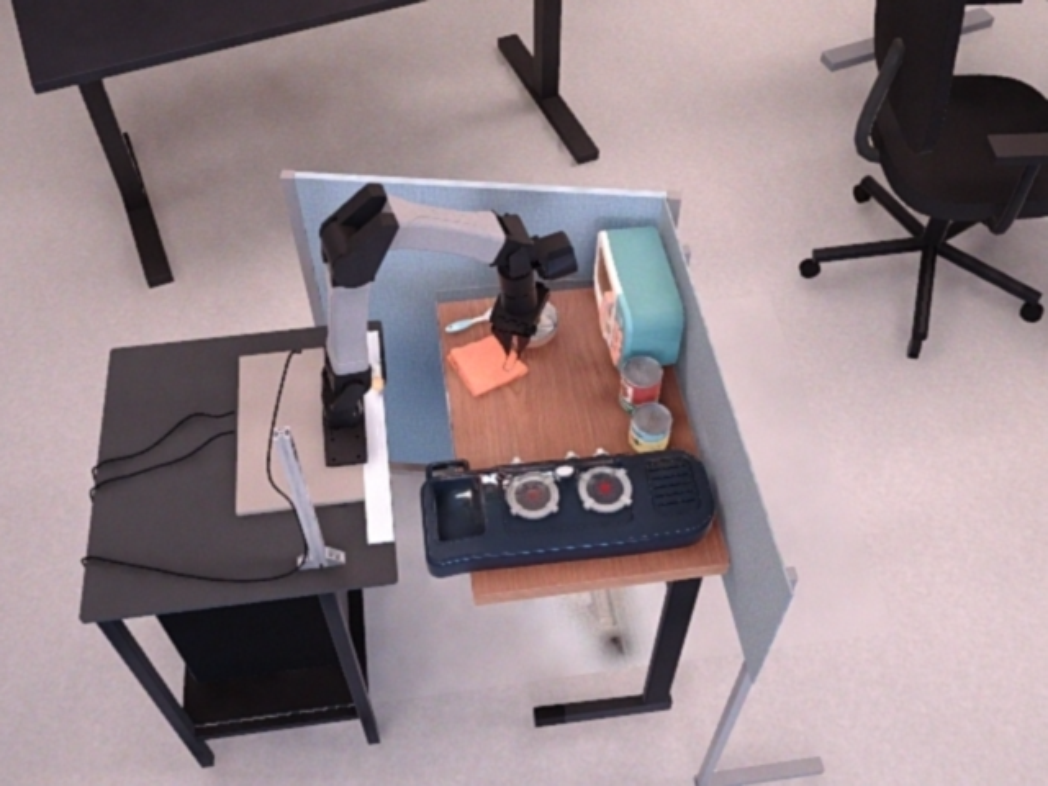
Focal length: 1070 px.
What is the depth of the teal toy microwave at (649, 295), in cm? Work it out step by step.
Actual size ≈ 14.0 cm
Edge pixels: (598, 303), (677, 291)
Size in pixels = √((677 - 598)² + (303 - 291)²) = 80 px
Distance = focal length × actual size / size in pixels = 1070 × 14.0 / 80 = 187.2 cm
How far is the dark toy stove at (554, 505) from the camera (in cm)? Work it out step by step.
Actual size ≈ 44.8 cm
Edge pixels: (422, 521), (710, 487)
Size in pixels = √((710 - 422)² + (521 - 487)²) = 290 px
Distance = focal length × actual size / size in pixels = 1070 × 44.8 / 290 = 165.3 cm
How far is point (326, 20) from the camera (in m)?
2.50
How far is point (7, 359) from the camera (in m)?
2.81
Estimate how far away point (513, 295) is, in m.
1.68
